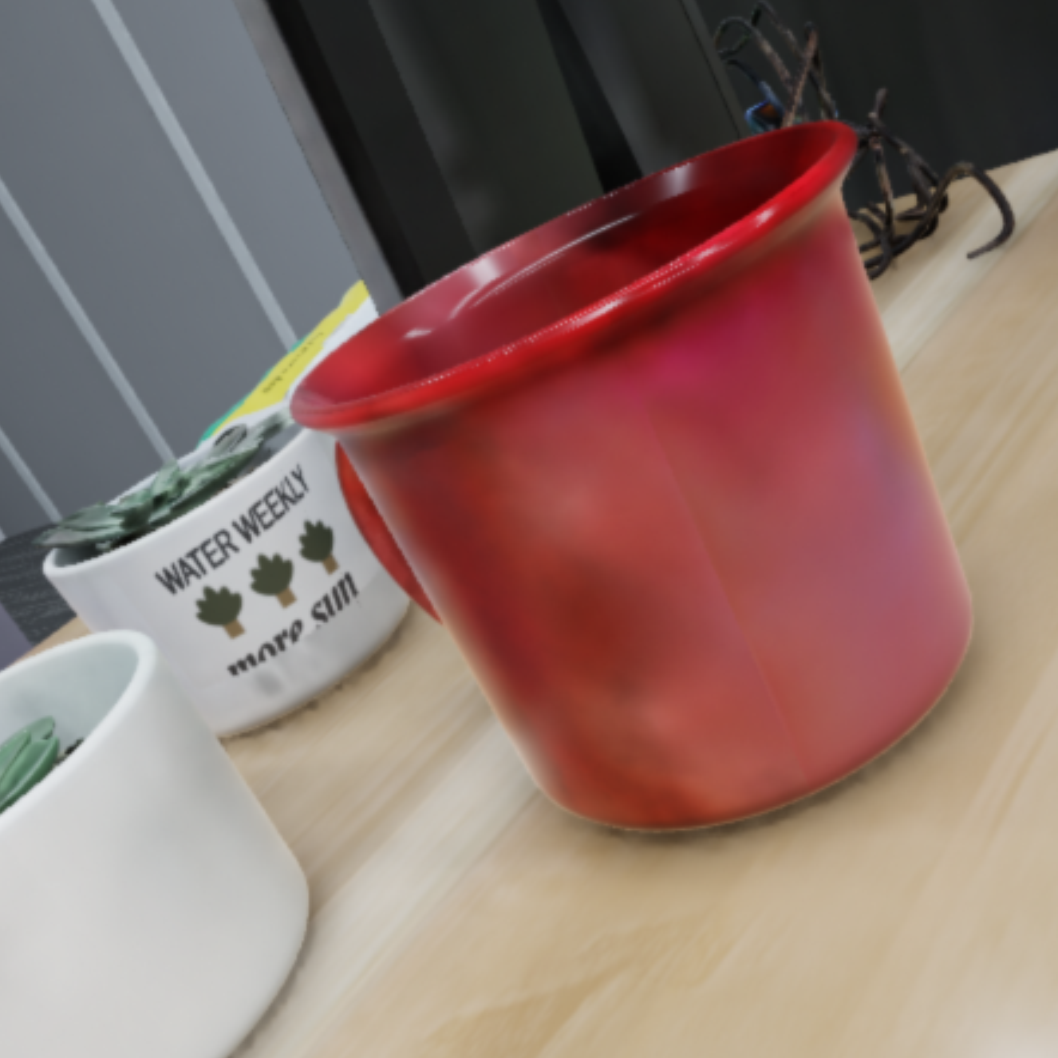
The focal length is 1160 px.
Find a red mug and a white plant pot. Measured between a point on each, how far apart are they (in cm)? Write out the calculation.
Red mug: at (566, 396), depth ≈ 14.0 cm
White plant pot: at (70, 929), depth ≈ 16.3 cm
Gap across the image ≈ 9.8 cm
Depth gap = 16.3 - 14.0 = 2.3 cm
Distance = √(gap across the image² + depth gap²) = √(9.8² + 2.3²) = 10.1 cm
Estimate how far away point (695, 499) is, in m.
0.147
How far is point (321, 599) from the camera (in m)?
0.283
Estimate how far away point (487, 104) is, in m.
0.254
